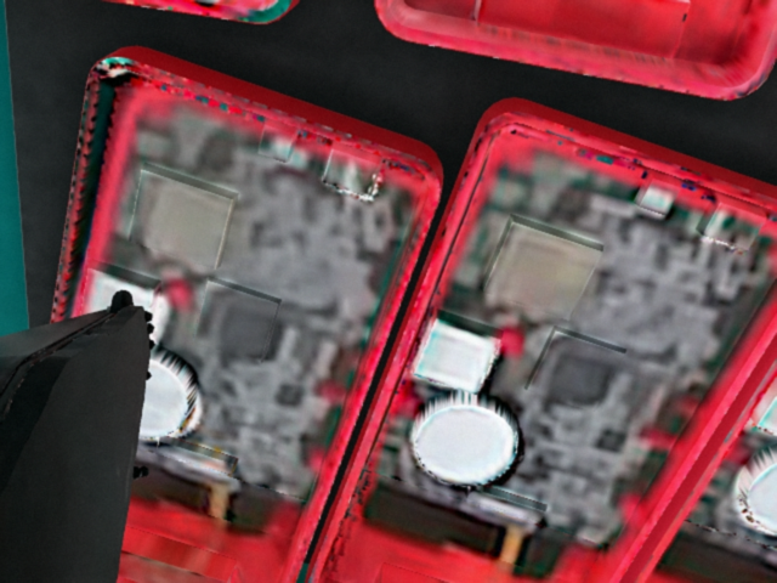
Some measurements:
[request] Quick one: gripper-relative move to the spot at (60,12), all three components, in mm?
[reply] Left: 69 mm / up: 20 mm / forward: 69 mm.
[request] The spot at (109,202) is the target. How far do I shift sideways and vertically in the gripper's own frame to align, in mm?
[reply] Left: 62 mm / down: 11 mm.
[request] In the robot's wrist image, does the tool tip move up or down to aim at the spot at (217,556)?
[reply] Down.
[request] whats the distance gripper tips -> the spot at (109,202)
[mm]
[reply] 84 mm.
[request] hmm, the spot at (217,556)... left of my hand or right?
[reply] Left.
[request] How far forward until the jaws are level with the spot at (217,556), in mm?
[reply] 53 mm.
